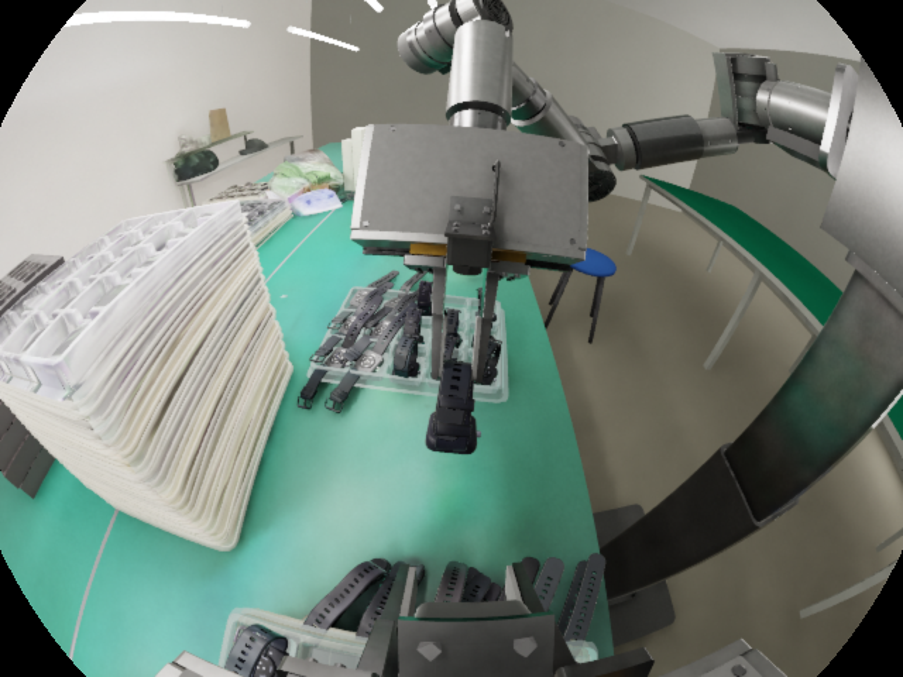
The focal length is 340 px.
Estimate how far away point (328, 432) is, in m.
0.425
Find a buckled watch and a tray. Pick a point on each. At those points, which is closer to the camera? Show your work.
Buckled watch: pixel (452, 411), depth ≈ 21.4 cm
Tray: pixel (225, 494), depth ≈ 28.4 cm
Comparison: 21.4 < 28.4
Answer: buckled watch
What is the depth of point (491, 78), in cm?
19.0
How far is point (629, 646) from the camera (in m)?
0.660
